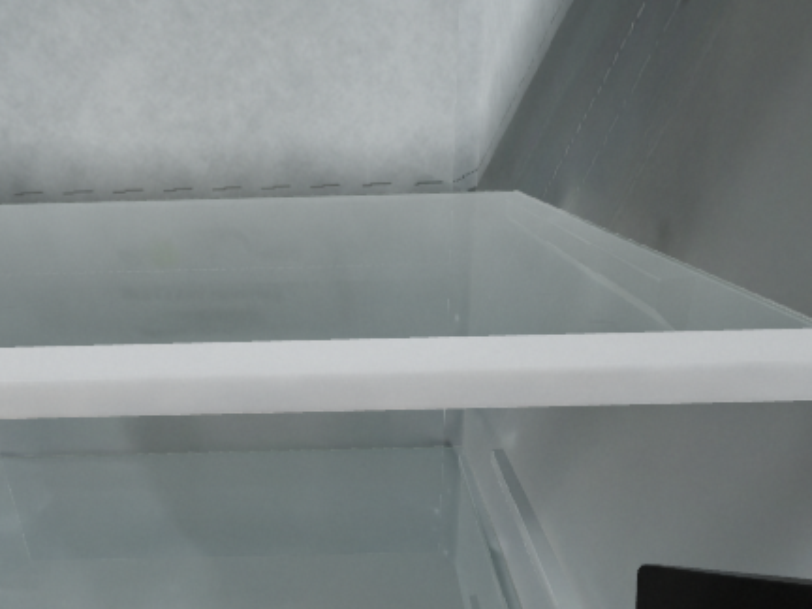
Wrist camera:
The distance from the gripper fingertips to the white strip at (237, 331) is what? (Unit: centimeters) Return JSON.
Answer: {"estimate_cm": 5.7}
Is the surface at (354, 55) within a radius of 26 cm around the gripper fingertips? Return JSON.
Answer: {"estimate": false}
